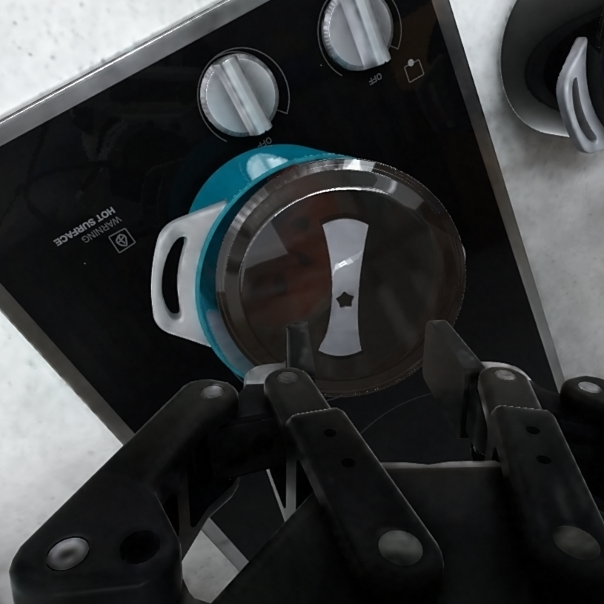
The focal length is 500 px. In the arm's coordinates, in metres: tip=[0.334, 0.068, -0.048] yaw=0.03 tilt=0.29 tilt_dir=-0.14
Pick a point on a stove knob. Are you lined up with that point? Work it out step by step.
Stove knob: at (362, 23)
Where the gripper would land: (317, 292)
Error right in the image ~ 0.047 m
Error up in the image ~ 0.117 m
Image right, in the arm's axes = (cos(yaw), sin(yaw)) = (cos(0.03), sin(0.03)) = (1.000, 0.030)
Image up, in the arm's axes = (-sin(yaw), cos(yaw)) = (-0.030, 1.000)
Move = error right * image right + error up * image up = 0.047 * (1.000, 0.030) + 0.117 * (-0.030, 1.000) = (0.043, 0.118) m
New position = tip + move = (0.334, 0.068) + (0.043, 0.118) = (0.377, 0.186) m
Length of the move = sqrt(0.043**2 + 0.118**2) = 0.126 m
Lined up (within 0.02 m)? 0.126 >= 0.02, so no
